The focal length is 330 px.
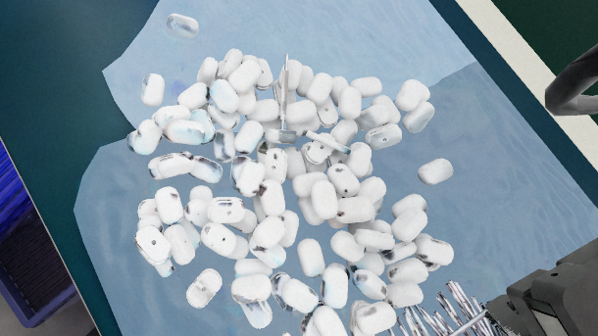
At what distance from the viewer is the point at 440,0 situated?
400 millimetres

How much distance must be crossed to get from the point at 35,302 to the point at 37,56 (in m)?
0.556

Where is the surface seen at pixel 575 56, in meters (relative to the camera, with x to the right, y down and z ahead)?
(0.308, -0.135, 0.442)

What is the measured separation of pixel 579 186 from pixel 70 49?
53.8 centimetres

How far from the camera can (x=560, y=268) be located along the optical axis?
0.152 metres

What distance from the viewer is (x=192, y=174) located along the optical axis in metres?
0.285

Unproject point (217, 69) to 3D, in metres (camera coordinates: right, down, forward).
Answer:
(-0.083, -0.096, 0.296)

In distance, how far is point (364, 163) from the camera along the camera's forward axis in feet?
1.031

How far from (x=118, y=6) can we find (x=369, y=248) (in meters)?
0.343

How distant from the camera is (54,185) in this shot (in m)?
0.262

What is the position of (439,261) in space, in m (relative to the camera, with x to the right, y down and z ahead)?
(0.112, 0.077, 0.321)

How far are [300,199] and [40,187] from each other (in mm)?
235

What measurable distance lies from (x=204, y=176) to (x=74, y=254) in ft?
0.429

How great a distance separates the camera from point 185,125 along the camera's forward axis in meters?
0.259

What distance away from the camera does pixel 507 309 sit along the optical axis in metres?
0.221

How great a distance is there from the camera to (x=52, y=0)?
0.280 metres

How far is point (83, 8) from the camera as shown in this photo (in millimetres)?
288

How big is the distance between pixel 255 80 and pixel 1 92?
243 millimetres
